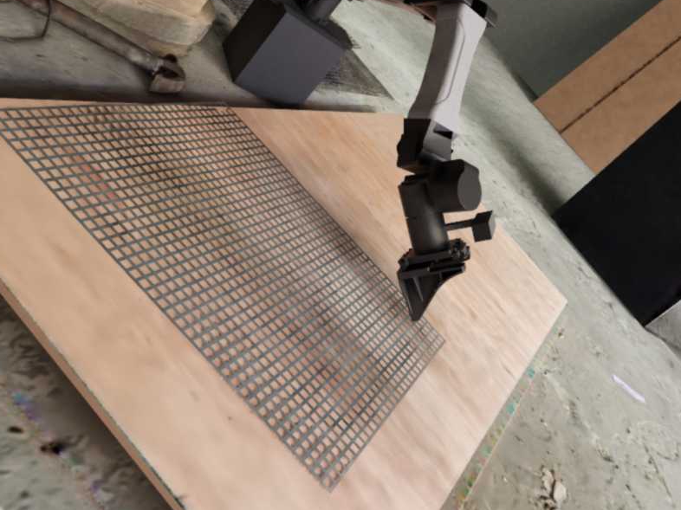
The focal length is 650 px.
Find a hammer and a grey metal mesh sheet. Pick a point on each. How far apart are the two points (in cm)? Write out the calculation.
Hammer: pixel (68, 17), depth ≈ 95.9 cm
Grey metal mesh sheet: pixel (250, 364), depth ≈ 69.0 cm
Difference across the image ≈ 58.2 cm
Depth difference = 95.9 − 69.0 = 26.9 cm
Distance = √(difference across the image² + depth difference²) = √(58.2² + 26.9²) = 64.1 cm
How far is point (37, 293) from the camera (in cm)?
56.5
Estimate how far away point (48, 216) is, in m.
0.630
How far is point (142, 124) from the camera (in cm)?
84.4
